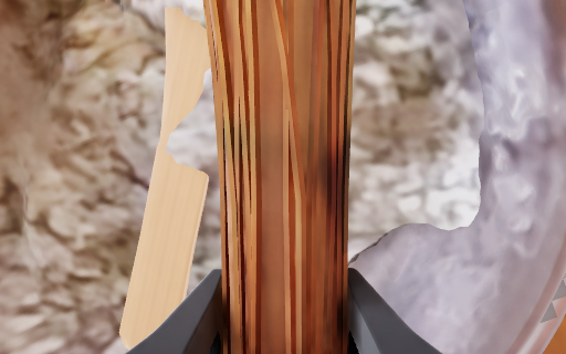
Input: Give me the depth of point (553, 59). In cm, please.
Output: It's roughly 17.6 centimetres from the lens.
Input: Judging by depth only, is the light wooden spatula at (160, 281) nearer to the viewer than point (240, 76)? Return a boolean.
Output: false
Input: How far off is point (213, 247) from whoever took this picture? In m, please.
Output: It's about 0.216 metres away.
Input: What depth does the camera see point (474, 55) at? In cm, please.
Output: Its depth is about 21.0 centimetres.
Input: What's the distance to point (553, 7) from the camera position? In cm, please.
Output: I'd estimate 17.0 centimetres.
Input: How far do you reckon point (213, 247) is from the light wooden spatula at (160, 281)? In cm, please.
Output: About 2.7 centimetres, straight-line.
